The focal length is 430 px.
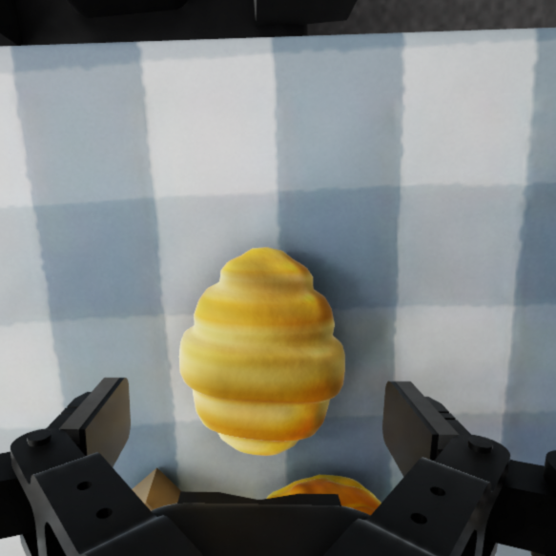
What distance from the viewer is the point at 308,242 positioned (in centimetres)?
19.4

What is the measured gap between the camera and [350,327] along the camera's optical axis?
0.663ft

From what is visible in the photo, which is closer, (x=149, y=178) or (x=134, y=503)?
(x=134, y=503)

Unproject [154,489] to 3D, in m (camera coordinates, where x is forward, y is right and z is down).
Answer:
(0.194, -0.058, 0.099)

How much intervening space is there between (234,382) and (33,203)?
11.8 centimetres

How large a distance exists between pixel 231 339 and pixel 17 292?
108 mm

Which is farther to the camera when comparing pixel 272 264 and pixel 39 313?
pixel 39 313

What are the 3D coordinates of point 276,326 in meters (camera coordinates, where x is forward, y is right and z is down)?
(0.157, -0.001, 0.018)

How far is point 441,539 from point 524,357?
0.562 ft

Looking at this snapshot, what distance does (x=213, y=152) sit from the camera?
185 mm

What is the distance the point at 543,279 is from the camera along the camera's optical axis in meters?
0.204

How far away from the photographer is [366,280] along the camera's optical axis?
0.652 feet

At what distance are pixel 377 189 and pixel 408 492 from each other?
14.1 cm

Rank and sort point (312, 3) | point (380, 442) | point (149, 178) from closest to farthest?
point (149, 178) → point (380, 442) → point (312, 3)

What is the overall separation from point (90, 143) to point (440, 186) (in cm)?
15.1

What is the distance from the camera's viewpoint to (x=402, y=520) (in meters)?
0.068

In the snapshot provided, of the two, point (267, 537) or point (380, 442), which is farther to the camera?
point (380, 442)

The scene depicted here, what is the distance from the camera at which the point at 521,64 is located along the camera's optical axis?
0.615 feet

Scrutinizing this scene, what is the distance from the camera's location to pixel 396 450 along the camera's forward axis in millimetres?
133

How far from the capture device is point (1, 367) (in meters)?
0.195

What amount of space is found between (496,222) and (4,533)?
20.6 cm

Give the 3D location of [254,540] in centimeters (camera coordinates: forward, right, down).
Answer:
(7.0, -0.4, 4.3)

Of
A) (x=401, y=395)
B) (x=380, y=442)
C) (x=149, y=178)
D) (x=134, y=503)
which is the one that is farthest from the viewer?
(x=380, y=442)
